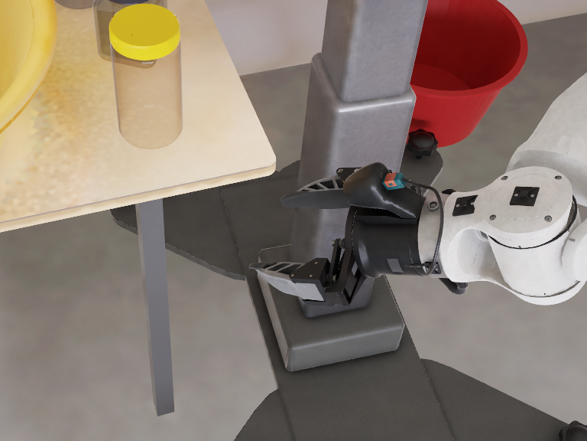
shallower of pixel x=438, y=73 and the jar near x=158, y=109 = the jar near x=158, y=109
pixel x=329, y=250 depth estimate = 4.8 feet
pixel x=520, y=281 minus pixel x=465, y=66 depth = -4.7 feet
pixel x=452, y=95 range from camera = 6.2 feet
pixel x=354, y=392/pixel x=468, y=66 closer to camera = pixel x=354, y=392
